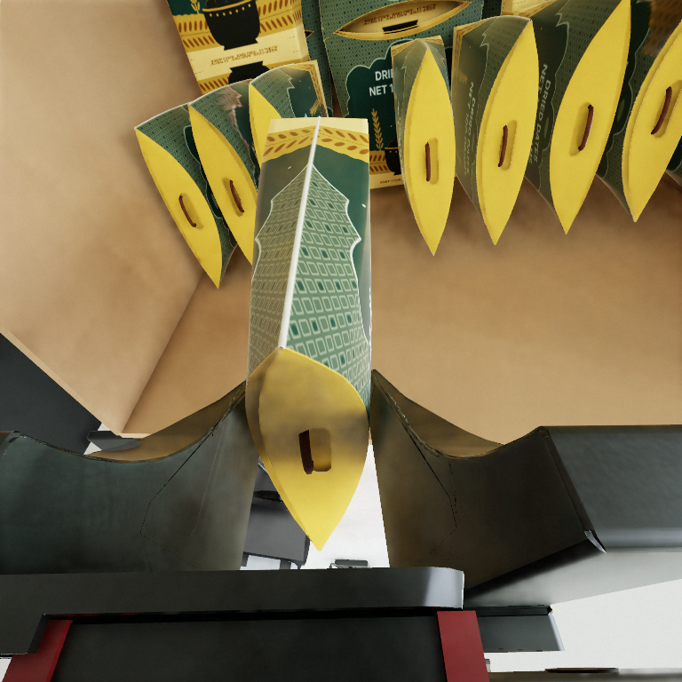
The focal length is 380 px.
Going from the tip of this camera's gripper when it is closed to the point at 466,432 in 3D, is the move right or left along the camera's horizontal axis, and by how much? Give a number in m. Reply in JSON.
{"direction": "right", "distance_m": 0.037}

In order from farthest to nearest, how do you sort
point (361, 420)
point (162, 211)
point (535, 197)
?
point (535, 197) > point (162, 211) > point (361, 420)

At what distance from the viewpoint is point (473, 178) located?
0.971 ft

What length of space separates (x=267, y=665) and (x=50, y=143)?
0.303 metres

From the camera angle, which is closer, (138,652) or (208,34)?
(138,652)

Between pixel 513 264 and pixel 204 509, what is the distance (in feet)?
0.998

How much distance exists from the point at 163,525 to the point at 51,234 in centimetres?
23.8

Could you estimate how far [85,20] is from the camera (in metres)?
0.266

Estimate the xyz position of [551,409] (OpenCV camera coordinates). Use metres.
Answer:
(0.121, 0.040, 0.218)

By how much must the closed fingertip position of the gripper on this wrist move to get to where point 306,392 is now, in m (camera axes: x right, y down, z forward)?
(0.002, 0.002, -0.056)

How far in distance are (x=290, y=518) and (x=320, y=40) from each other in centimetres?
48.4

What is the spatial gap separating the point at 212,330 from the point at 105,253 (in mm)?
98

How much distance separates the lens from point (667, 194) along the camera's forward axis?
341mm

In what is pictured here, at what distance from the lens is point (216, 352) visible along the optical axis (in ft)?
1.007

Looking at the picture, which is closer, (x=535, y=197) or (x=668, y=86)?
(x=668, y=86)

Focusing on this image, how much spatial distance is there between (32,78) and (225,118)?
112 millimetres

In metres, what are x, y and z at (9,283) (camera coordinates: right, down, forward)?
(-0.177, -0.031, 0.201)

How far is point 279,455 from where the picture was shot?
0.415 ft

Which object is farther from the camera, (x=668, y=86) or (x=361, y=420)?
(x=668, y=86)

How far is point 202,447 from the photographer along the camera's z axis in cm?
8.0

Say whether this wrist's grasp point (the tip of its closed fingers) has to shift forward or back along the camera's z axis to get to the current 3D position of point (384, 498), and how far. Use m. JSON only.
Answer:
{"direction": "back", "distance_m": 0.027}

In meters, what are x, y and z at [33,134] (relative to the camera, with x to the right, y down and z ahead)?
(-0.179, -0.120, 0.219)

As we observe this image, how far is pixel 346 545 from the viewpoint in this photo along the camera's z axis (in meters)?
0.774

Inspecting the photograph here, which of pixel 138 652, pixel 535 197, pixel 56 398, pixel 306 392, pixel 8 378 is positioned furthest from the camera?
pixel 56 398

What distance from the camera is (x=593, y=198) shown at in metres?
0.356

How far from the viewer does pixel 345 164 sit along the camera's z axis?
0.132 metres

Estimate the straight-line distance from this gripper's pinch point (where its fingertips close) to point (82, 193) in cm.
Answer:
22.2
